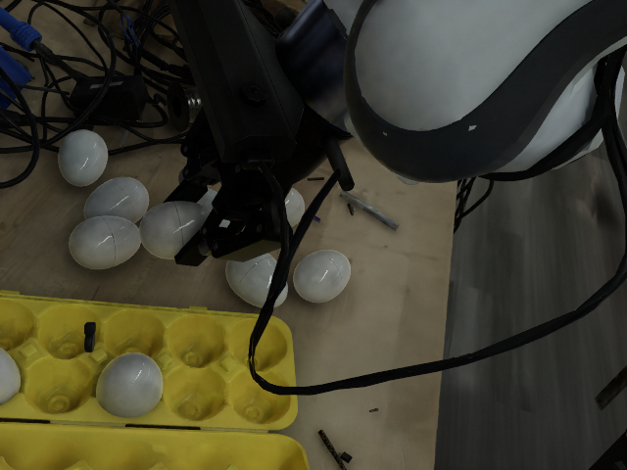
Give me the difference in range between the white egg at 79,165 and pixel 531,128, the first being farther. Spell it out.
Fourteen inches
Between pixel 229,244 and pixel 494,327, which is further from where the shot was taken?
Pixel 494,327
Could you check which is nearer to the camera, pixel 281,440 or pixel 129,104?
Pixel 281,440
what's the real distance pixel 229,244 to the white egg at 79,165
Spell it out.
Nine inches
What is the Euclidean distance between pixel 156,329 and pixel 494,327? Spell it out.
Sixty-four inches
In this picture, how far from the camera is pixel 156,329? Spell it out.
Twenty-one inches
